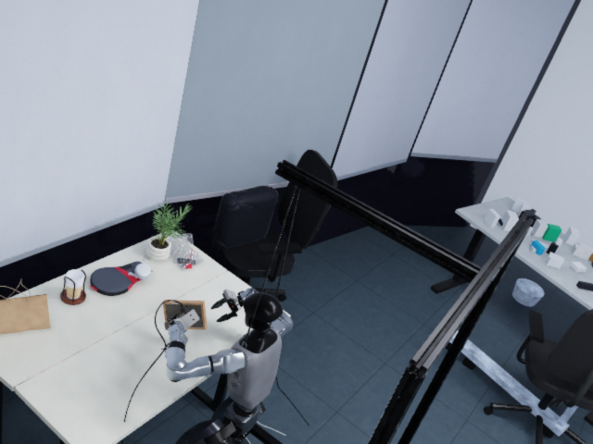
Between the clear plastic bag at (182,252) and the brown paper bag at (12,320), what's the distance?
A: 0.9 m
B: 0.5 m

A

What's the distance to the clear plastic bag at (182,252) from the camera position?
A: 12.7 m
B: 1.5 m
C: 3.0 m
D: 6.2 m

C

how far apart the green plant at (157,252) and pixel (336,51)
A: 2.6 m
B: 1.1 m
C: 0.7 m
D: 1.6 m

D

